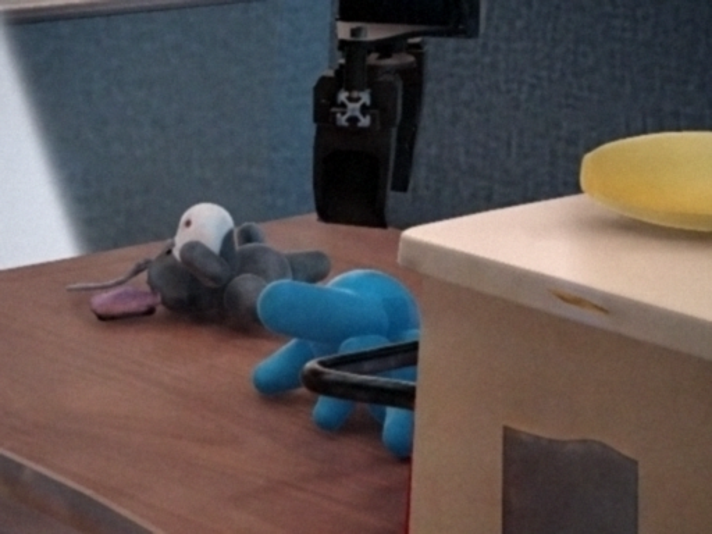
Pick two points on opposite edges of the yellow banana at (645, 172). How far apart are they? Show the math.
Real size ≈ 2.4 cm
Endpoints: (645, 135), (645, 221)
Size in the image = 221 - 135 = 86 px
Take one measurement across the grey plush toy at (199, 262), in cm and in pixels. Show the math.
Real size ≈ 4.4 cm
Endpoints: (197, 314), (202, 203)
Size in the image = √((202 - 197)² + (314 - 203)²) = 111 px
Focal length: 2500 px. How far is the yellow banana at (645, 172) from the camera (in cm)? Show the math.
Depth = focal length · real size / size in the image = 2500 · 2.4 / 86 = 69.8 cm
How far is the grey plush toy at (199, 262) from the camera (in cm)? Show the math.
Depth = focal length · real size / size in the image = 2500 · 4.4 / 111 = 99.1 cm
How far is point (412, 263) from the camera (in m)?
0.69
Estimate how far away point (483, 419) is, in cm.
69.4
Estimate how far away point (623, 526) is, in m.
0.66
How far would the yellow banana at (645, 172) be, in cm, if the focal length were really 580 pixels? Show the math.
Depth = focal length · real size / size in the image = 580 · 2.4 / 86 = 16.2 cm
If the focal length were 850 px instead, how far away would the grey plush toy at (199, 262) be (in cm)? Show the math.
Depth = focal length · real size / size in the image = 850 · 4.4 / 111 = 33.7 cm
